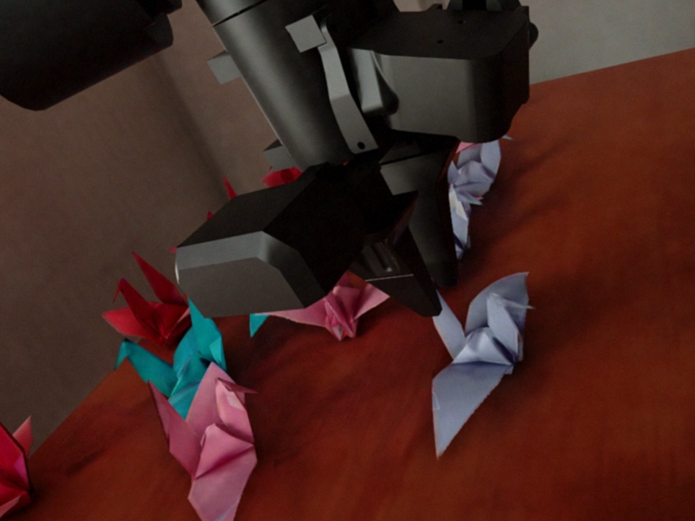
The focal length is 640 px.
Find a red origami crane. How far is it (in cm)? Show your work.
Position in the image: (152, 320)
Opposite edges: (117, 284), (179, 334)
Apparent size = √((179 − 117)² + (334 − 284)²) = 80 px
Actual size ≈ 5.5 cm
Distance from the camera = focal length × actual size / apparent size = 640 × 5.5 / 80 = 44.0 cm
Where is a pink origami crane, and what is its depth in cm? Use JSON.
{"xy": [227, 457], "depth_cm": 31.8}
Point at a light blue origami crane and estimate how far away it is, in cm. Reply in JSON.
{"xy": [485, 369], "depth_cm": 30.8}
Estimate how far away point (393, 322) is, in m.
0.39
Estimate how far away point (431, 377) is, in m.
0.34
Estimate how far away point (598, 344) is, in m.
0.32
